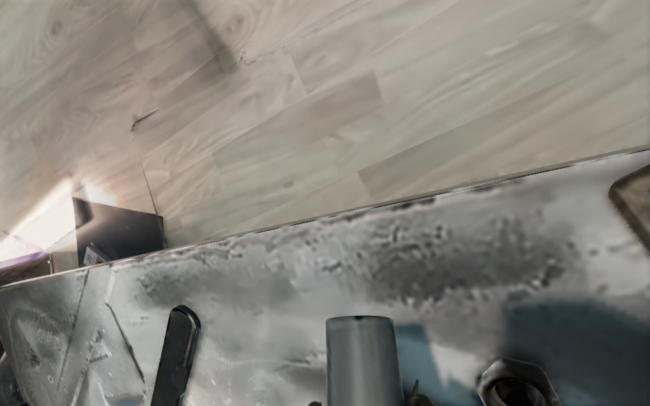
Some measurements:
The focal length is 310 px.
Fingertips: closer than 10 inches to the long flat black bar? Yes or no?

Yes

